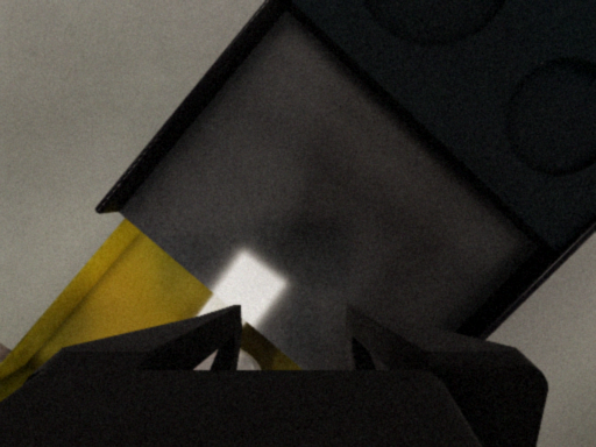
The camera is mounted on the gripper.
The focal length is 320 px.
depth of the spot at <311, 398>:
4.9 cm.
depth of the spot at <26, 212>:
24.8 cm.
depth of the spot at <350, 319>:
12.0 cm.
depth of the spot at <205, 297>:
24.4 cm.
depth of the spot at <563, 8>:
15.7 cm.
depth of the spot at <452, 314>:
18.8 cm.
